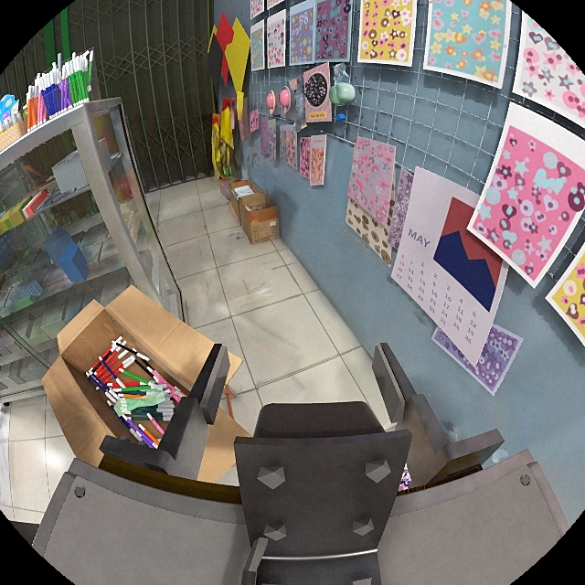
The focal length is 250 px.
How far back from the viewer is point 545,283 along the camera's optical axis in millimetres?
331

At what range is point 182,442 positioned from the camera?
0.070m

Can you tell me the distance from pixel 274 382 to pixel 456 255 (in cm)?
84.3

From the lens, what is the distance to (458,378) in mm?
640

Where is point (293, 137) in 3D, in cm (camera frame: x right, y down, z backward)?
(0.6, -71.7, -101.0)

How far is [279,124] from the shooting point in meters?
1.124

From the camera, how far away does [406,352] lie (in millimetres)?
863

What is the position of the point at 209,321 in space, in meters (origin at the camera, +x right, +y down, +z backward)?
(-0.424, 0.148, -1.234)

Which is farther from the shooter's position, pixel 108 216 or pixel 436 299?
pixel 436 299

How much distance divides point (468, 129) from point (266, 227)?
4.447 ft

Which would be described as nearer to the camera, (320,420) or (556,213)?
(320,420)

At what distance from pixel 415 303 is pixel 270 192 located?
1.226 m

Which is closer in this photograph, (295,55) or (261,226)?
(295,55)

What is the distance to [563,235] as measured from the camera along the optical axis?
23.7 centimetres

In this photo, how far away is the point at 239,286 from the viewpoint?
4.589 feet

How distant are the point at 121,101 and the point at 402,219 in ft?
3.218

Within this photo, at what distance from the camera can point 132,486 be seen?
44mm
